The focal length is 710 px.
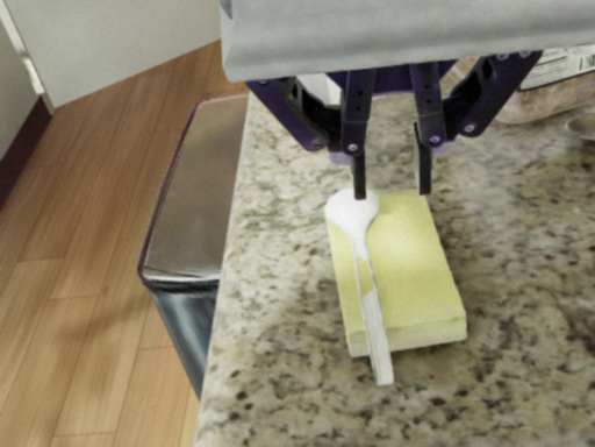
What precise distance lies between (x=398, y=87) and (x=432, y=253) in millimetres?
129

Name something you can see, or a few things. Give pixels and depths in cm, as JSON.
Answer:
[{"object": "white plastic spoon", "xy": [337, 207], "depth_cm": 45.7}, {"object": "kitchen sponge", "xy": [428, 309], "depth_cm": 39.1}]

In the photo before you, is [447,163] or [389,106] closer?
[447,163]

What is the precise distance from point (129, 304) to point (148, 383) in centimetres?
28.3

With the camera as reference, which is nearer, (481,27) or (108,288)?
(481,27)

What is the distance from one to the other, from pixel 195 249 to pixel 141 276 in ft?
0.272

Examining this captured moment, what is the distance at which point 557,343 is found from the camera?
1.267 feet

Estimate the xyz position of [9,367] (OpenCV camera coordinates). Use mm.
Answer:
(-723, 361, 1774)

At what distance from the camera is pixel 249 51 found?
0.207 metres

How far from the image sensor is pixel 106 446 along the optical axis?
154.7 centimetres

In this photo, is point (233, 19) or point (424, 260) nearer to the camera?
point (233, 19)

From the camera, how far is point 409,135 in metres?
0.557

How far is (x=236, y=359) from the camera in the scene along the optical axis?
417 mm

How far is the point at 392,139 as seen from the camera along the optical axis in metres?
0.557

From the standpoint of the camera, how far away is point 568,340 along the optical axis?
387 millimetres

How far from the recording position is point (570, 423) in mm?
350

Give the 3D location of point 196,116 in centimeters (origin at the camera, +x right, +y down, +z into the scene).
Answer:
(-17.9, -18.9, 125.3)

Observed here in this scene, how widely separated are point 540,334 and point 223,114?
925mm
